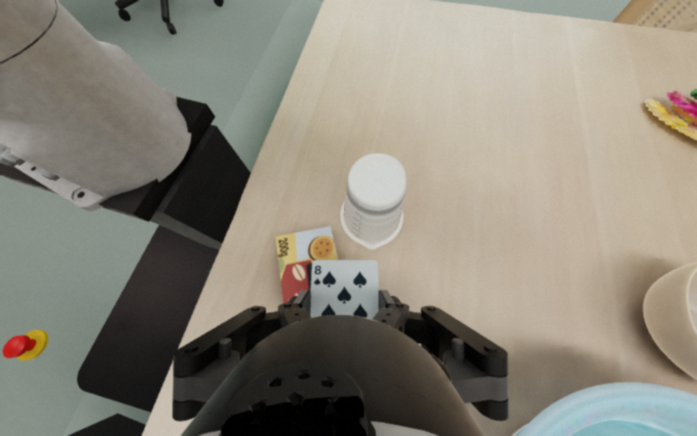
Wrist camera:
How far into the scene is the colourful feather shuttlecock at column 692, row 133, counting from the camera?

0.318 metres

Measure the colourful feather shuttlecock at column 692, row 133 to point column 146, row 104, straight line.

0.680 metres

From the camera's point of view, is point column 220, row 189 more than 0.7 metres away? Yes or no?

no

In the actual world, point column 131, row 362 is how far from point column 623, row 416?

1.064 metres

